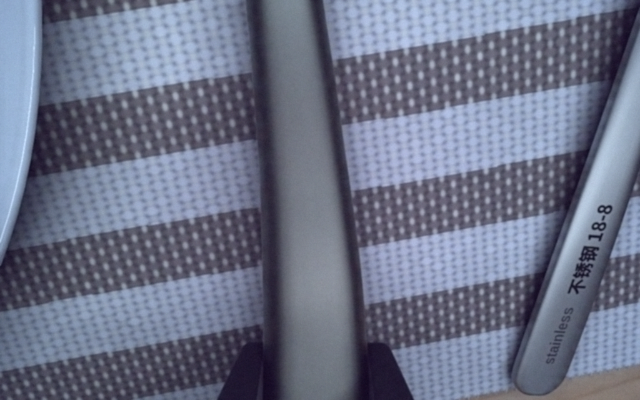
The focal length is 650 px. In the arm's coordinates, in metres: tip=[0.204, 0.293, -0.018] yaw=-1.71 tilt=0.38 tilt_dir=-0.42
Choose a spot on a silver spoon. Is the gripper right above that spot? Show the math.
Silver spoon: at (597, 218)
Spot straight below the gripper: (308, 321)
Offset right in the image: about 0.049 m
Offset up in the image: about 0.021 m
Image right, in the arm's axes = (cos(yaw), sin(yaw)) = (cos(-1.71), sin(-1.71)) = (-0.139, -0.990)
Image up, in the arm's axes = (-sin(yaw), cos(yaw)) = (0.990, -0.139)
Move = offset right * image right + offset up * image up = 0.049 * (-0.139, -0.990) + 0.021 * (0.990, -0.139) = (0.014, -0.051) m
Goal = tip + move = (0.204, 0.293) + (0.014, -0.051) = (0.218, 0.242) m
Distance to move = sqrt(0.014^2 + (-0.051)^2) = 0.053 m
Lined up (within 0.02 m)? 0.053 >= 0.02, so no
